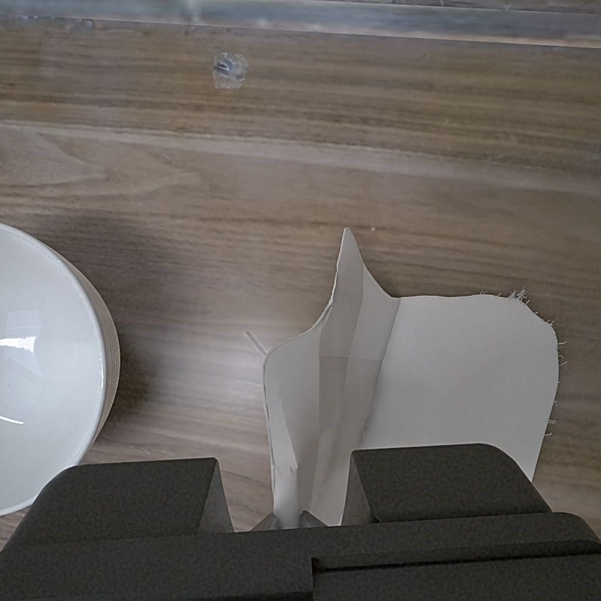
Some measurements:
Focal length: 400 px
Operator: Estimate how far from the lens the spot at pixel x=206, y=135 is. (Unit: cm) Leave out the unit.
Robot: 24.3
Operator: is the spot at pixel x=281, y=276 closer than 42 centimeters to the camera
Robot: Yes.
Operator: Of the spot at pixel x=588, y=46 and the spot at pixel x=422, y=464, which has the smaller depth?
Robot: spot at pixel x=422, y=464
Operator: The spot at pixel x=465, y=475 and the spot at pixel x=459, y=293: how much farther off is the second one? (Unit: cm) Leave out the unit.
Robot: 18.3
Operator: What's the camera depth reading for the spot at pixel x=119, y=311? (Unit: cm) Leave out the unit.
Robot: 25.0
